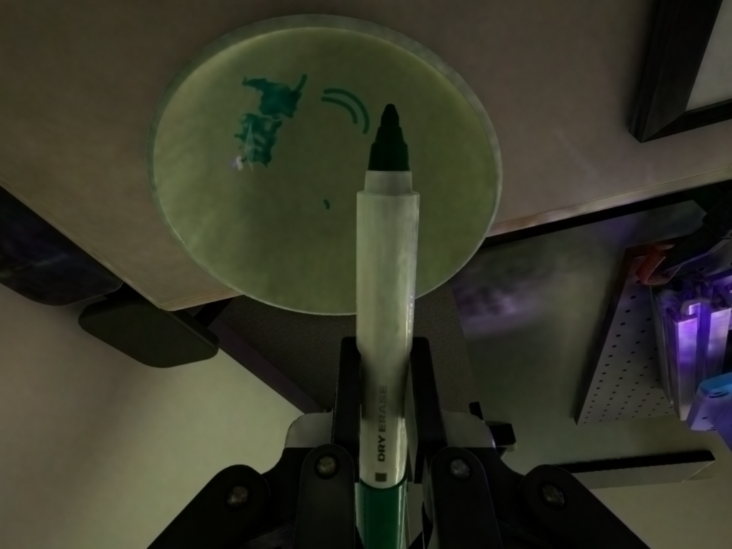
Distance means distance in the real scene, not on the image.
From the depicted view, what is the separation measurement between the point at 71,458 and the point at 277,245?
1.184 metres

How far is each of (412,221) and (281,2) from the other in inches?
5.47

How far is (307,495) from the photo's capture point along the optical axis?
73 millimetres

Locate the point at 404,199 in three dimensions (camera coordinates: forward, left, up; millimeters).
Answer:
(91, -10, 19)

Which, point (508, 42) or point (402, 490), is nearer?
point (402, 490)

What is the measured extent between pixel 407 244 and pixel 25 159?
0.260 m

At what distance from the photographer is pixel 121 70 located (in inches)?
7.10

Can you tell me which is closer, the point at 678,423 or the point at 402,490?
the point at 402,490

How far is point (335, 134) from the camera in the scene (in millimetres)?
201

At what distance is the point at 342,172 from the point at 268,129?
49mm

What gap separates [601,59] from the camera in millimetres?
181

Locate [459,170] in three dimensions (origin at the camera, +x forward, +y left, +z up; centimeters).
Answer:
(18.0, -4.8, 5.3)

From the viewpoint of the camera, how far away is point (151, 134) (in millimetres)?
128

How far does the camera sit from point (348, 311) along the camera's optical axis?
0.699ft

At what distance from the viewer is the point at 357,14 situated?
0.165m

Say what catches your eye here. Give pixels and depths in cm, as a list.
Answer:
- white marker (379, 212): 9.1 cm

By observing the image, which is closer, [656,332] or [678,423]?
[656,332]

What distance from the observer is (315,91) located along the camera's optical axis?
7.13 inches
